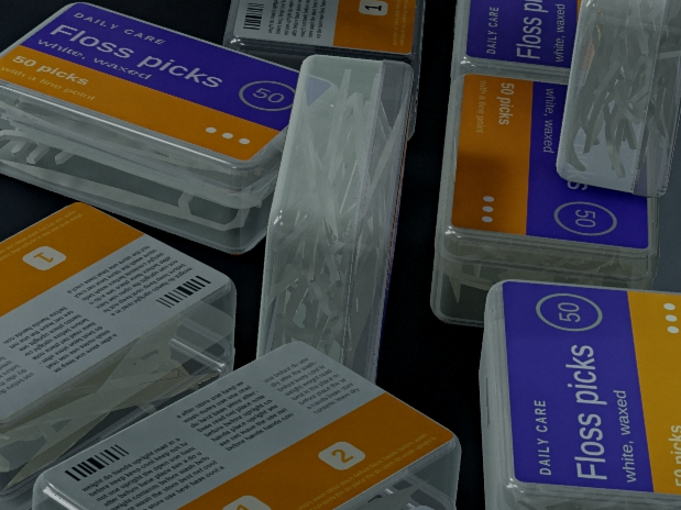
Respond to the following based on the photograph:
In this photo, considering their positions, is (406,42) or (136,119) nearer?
(136,119)

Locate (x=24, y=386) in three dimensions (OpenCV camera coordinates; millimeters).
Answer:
(-71, 30, 634)

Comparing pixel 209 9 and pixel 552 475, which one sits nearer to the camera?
pixel 552 475

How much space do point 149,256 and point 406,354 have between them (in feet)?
0.241

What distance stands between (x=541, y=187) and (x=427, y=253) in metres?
0.042

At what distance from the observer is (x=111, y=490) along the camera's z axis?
60.6 cm

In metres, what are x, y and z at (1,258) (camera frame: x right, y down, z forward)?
(-0.082, 0.001, 0.677)

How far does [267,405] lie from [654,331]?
10.1 cm

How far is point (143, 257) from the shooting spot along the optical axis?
68.3 centimetres

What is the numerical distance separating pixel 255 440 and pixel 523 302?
89 mm

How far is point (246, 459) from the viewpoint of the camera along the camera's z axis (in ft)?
2.031

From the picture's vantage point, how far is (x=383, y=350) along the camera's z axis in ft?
2.337

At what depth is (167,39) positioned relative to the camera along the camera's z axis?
0.778m

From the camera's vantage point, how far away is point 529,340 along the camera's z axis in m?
0.668

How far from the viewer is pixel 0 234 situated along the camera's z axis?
0.742 m

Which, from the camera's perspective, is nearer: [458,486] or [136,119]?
[458,486]

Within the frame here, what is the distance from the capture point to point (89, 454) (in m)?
0.616
